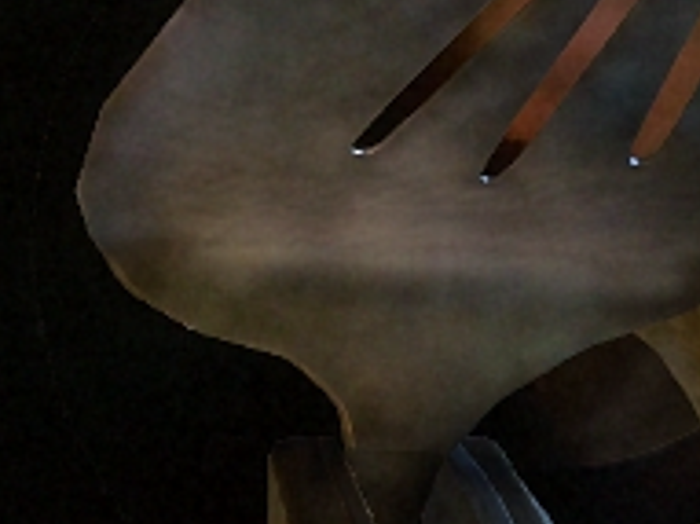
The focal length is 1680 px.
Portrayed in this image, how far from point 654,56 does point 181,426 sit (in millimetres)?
344

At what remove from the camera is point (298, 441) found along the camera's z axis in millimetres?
163

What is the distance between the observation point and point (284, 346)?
152 mm

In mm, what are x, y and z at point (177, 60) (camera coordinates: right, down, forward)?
(-11, -13, 111)

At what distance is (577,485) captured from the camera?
481 millimetres

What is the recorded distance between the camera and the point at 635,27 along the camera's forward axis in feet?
0.36

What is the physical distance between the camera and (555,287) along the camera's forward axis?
153 millimetres

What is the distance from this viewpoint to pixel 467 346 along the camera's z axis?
0.15 metres

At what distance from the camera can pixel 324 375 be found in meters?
0.15

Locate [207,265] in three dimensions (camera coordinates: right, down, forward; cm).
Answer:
(-1.2, 0.0, 14.6)

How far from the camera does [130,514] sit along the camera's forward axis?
41.7 cm

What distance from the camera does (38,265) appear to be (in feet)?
1.36

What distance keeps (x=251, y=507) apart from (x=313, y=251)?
30.7cm

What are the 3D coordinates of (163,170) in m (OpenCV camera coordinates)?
(-0.014, -0.007, 0.129)

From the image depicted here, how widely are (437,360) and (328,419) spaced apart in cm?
33.6

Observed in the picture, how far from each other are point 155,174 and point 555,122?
3.0 centimetres
